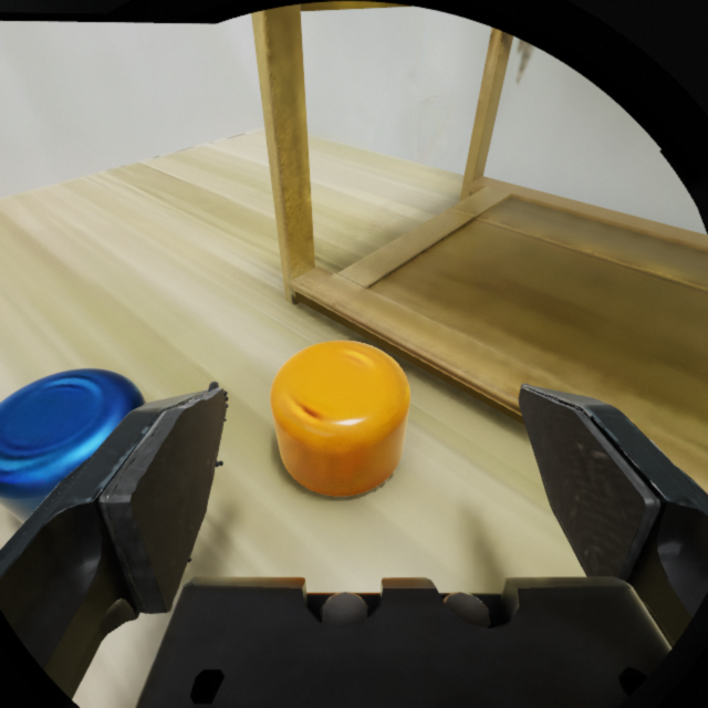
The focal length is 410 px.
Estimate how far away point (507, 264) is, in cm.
24.7
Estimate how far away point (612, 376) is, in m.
0.178
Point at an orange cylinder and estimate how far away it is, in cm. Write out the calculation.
Location: (309, 470)
Edge pixels: (281, 456), (402, 452)
Span in the image = √((402 − 281)² + (456 − 452)²) = 121 px
Actual span ≈ 4.6 cm
Depth = focal length × actual span / span in the image = 410 × 4.6 / 121 = 15.6 cm
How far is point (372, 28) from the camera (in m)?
0.384
